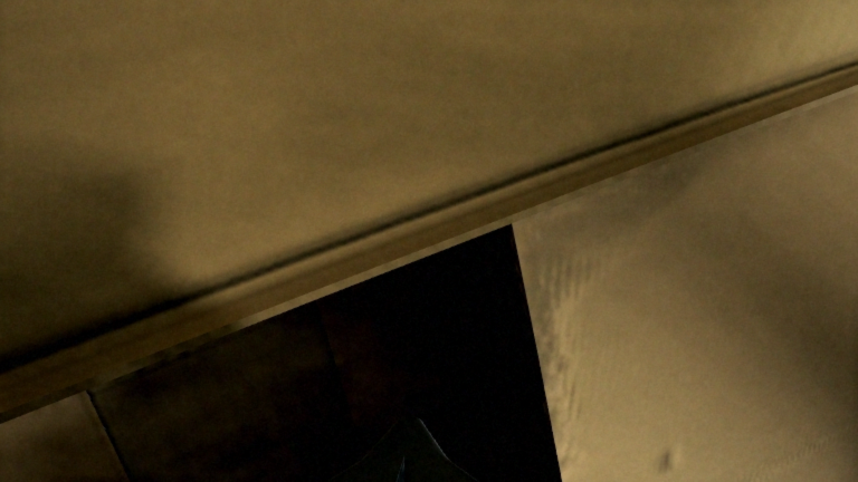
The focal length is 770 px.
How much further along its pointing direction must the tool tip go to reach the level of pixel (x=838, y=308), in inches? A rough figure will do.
4 in

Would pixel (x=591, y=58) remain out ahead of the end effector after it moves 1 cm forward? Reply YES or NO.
YES

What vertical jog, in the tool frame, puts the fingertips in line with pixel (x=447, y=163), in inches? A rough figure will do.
up: 2 in

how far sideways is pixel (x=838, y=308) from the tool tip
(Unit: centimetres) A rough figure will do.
right: 14 cm

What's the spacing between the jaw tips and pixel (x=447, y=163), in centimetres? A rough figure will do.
6 cm

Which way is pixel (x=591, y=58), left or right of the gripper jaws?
right

